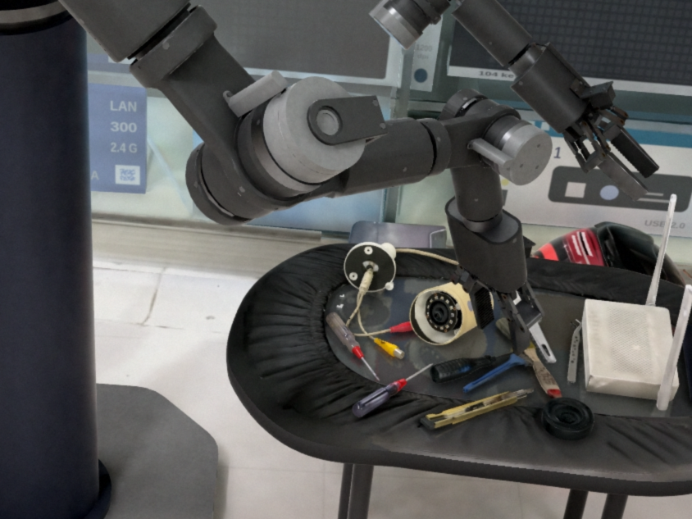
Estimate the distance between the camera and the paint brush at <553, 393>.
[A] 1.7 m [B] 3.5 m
[A]
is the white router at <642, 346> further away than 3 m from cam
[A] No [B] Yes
[A]
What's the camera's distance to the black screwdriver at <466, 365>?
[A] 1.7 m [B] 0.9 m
[A]
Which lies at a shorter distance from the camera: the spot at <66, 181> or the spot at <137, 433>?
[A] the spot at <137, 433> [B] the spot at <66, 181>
[B]
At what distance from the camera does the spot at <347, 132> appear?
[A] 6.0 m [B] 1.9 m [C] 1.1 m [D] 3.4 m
[C]
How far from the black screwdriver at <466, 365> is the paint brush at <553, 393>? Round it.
0.1 m
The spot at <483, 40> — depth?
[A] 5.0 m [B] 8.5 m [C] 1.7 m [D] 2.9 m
[C]
